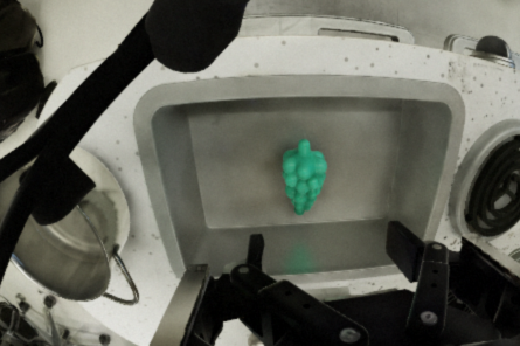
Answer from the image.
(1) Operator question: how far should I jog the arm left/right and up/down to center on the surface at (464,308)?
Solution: Right by 22.7 cm / down by 15.2 cm.
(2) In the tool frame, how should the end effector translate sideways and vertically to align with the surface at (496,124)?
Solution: Right by 16.3 cm / up by 7.9 cm.
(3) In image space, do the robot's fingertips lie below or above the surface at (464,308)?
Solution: Above.
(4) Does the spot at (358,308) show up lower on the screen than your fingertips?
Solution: Yes.
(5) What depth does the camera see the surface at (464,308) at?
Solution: 27.9 cm.
